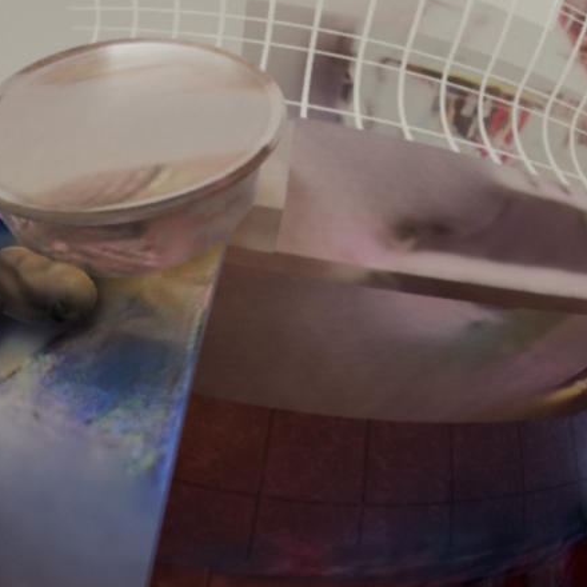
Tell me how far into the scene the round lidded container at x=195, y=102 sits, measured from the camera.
0.305 meters
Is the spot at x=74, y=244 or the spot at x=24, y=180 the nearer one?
the spot at x=24, y=180
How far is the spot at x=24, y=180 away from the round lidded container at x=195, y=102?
0.165 meters
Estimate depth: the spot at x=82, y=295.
0.287 meters
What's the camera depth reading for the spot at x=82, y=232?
0.266 meters
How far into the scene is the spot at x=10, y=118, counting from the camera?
0.259 meters
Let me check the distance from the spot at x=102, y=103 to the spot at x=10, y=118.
0.094 meters
